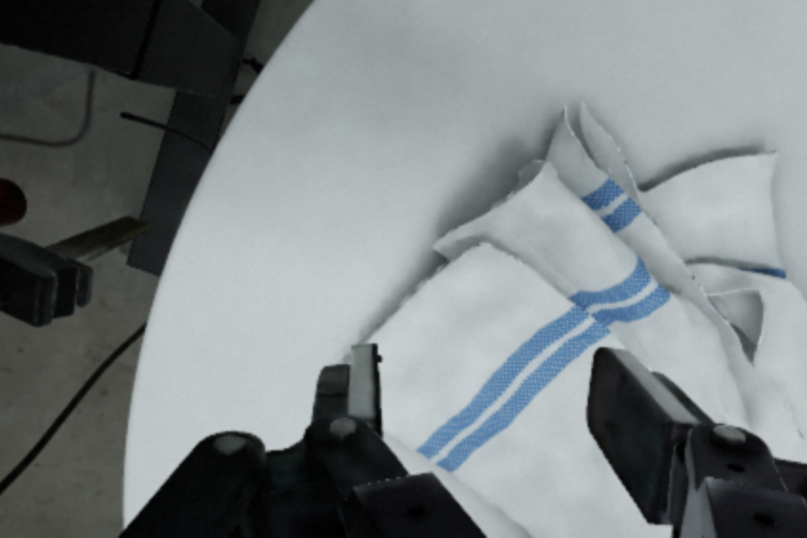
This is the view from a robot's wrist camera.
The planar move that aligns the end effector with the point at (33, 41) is 8.1 inches to the left and 3.2 inches up.
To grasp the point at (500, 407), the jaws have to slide right.
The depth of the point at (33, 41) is 14.8 inches.
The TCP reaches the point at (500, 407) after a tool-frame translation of 1.7 inches to the right, 3.8 inches down and 6.5 inches forward.
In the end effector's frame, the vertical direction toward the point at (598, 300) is down.
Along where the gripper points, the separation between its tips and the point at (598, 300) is 6.3 inches.
